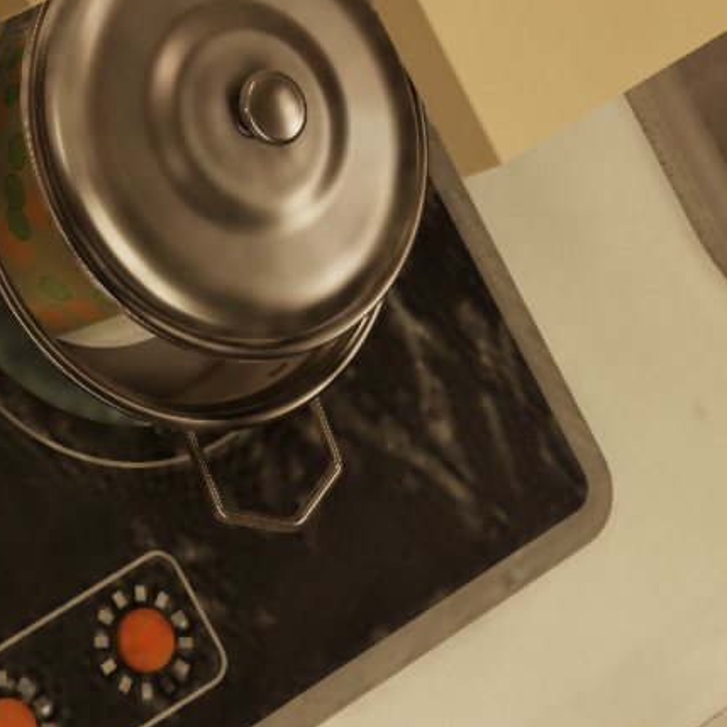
### Which is farther out, the spot at pixel <448, 78> or the spot at pixel <422, 715>?
The spot at pixel <422, 715>, I'd say.

### How far is the silver metal pot near <80, 377> from me, looking through this camera? Round it.
I'd say 4 feet.

### Tell me how far into the scene the spot at pixel <439, 149> sits, measured from the camera. Round it.
Depth: 4 feet.

### Is the camera more than 3.1 feet away from the spot at pixel <222, 704>? (Y/N)
Y

### Checking: how far is the spot at pixel <227, 641> from my camera right now? Round it.
Roughly 4 feet.

### Guess how far the spot at pixel <102, 614> is from the lens. Round it.
It's roughly 4 feet from the lens.

